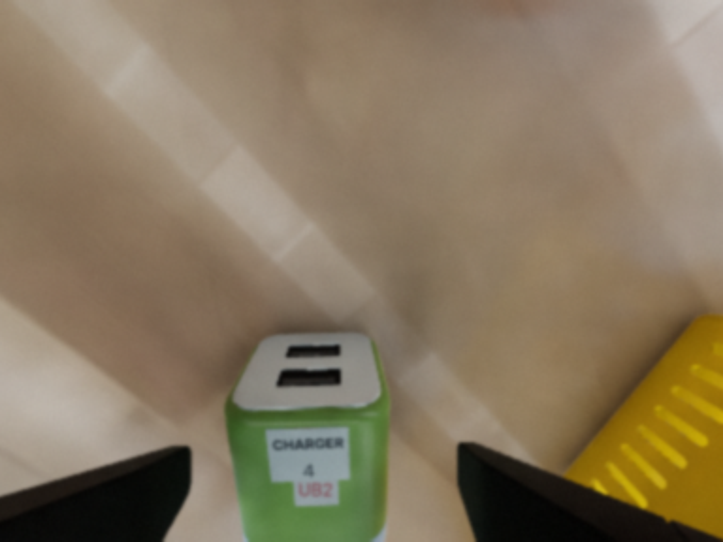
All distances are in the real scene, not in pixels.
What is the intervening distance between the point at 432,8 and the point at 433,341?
0.262 ft

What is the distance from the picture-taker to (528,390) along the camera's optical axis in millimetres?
90

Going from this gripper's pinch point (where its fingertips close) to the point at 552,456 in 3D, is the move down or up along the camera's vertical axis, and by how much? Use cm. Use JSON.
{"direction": "down", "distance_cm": 1.9}

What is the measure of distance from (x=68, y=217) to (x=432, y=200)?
0.298 ft

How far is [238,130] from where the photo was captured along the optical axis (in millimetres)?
64

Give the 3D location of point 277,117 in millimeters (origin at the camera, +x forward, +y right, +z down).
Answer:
(64, -20, -36)

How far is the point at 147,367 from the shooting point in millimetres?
77

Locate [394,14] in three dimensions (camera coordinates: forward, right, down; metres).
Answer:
(0.061, 0.007, -0.055)

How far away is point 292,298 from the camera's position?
0.076 meters

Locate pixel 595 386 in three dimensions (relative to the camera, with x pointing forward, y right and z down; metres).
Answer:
(0.092, 0.071, 0.036)

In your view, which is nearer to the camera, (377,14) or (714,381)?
(377,14)

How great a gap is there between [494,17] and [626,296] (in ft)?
0.262

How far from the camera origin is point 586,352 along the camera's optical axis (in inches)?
3.47

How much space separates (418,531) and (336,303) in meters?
0.093

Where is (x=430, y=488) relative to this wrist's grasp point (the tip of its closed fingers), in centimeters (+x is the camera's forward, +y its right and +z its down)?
(3.6, 3.4, 3.1)

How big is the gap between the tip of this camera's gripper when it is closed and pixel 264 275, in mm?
46

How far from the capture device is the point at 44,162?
6.1cm

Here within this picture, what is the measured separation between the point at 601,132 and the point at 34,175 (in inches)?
5.37

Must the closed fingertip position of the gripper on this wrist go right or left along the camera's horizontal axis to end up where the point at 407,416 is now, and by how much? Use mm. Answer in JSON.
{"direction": "right", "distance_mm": 25}

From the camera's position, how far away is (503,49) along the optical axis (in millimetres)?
65

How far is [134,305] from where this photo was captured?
0.237 ft

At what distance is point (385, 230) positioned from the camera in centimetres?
7.3

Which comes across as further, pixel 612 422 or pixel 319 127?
pixel 612 422

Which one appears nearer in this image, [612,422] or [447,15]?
[447,15]

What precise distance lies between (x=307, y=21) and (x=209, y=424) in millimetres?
110
